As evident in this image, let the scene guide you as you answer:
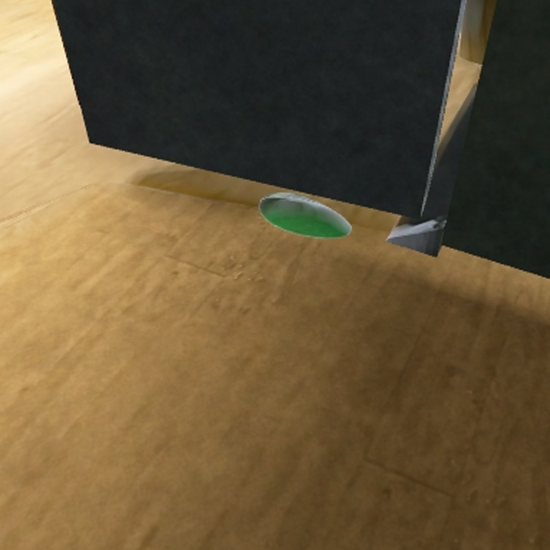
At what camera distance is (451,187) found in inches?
37.52

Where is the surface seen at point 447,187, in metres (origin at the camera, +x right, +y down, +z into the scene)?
(0.270, -0.139, 0.960)

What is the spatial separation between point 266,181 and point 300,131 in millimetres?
108

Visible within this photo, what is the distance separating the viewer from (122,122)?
92.3 centimetres

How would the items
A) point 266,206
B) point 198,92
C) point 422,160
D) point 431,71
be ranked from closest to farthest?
point 431,71, point 422,160, point 198,92, point 266,206

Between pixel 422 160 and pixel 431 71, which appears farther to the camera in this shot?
pixel 422 160

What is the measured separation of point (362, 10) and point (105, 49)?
1.184ft

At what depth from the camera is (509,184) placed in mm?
773

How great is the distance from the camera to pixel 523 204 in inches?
30.79

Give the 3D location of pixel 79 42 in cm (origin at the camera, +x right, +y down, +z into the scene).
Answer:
(-25.8, -31.2, 85.2)

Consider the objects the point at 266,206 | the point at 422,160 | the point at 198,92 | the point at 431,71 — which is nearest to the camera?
the point at 431,71

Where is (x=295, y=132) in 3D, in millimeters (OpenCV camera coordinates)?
(27, -189, 823)

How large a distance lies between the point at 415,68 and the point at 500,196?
0.685 feet

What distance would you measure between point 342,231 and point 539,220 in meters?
0.264

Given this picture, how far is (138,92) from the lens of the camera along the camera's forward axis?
2.867 ft

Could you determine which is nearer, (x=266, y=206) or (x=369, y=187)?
(x=369, y=187)

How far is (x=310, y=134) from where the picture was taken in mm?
815

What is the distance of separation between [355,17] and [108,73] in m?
0.366

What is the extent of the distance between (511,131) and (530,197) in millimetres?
96

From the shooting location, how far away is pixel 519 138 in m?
0.726

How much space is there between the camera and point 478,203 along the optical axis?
31.99 inches

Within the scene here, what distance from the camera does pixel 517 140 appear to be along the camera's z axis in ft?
2.389
